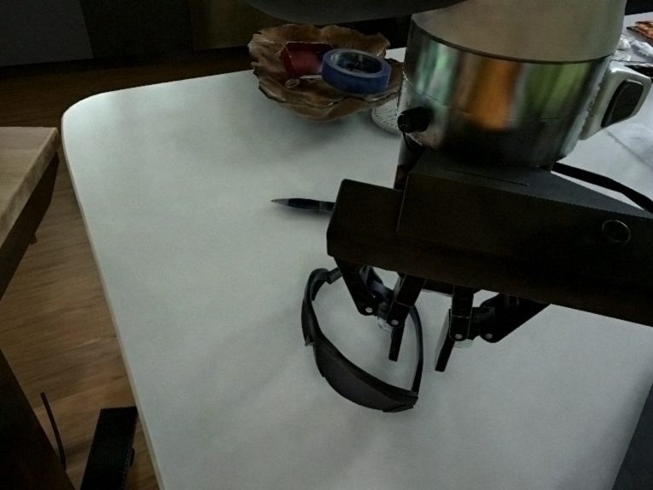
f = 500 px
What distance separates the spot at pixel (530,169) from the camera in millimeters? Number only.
214
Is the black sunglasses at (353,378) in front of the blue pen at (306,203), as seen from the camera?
Yes.
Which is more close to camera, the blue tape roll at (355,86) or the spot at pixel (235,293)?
spot at pixel (235,293)
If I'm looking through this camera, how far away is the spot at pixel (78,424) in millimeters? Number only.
1094
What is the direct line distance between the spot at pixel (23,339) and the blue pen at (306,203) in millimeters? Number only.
1090
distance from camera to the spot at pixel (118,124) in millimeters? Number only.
641
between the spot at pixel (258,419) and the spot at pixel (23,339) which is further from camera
spot at pixel (23,339)
